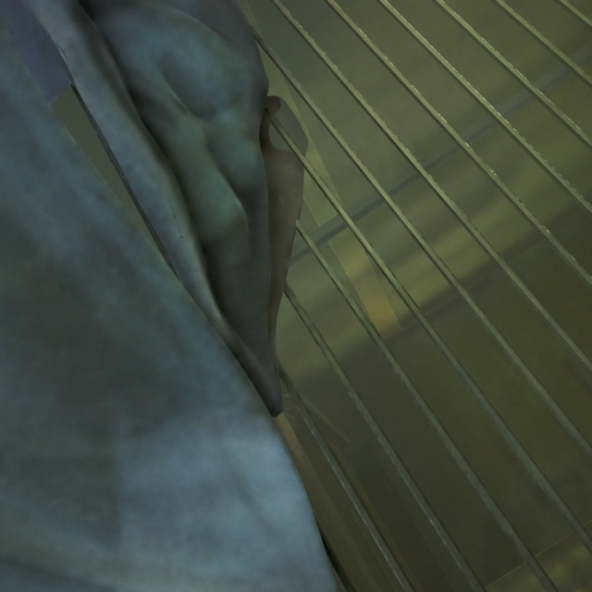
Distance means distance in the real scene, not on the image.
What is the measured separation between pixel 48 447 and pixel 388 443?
0.088m

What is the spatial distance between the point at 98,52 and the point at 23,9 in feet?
0.247

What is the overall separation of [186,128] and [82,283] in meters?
0.064

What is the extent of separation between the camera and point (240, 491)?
0.185m

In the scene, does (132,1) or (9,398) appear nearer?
(9,398)

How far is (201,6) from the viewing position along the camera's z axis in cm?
24.4

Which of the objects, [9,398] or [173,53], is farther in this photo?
[173,53]

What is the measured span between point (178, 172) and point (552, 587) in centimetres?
14.8

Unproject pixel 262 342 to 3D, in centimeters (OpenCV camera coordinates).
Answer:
(-1.0, 1.4, 21.1)

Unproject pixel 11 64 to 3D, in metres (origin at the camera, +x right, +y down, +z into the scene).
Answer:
(-0.068, -0.055, 0.170)

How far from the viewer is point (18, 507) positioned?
0.564 ft

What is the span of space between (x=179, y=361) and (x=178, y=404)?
0.012 metres

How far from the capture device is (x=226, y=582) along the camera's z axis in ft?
0.581

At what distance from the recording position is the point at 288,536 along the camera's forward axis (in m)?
0.182

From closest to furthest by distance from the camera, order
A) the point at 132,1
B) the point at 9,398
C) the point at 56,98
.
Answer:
1. the point at 9,398
2. the point at 132,1
3. the point at 56,98

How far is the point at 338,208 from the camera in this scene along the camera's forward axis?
23.0 centimetres

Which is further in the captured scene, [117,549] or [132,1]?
[132,1]

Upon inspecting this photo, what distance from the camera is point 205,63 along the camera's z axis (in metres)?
0.228

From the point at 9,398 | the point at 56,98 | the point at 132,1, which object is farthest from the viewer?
the point at 56,98

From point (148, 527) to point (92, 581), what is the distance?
0.022 m

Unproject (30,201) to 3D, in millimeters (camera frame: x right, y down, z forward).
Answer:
(-62, -22, 166)

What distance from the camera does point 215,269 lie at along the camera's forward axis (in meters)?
0.212

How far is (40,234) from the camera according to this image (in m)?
0.168
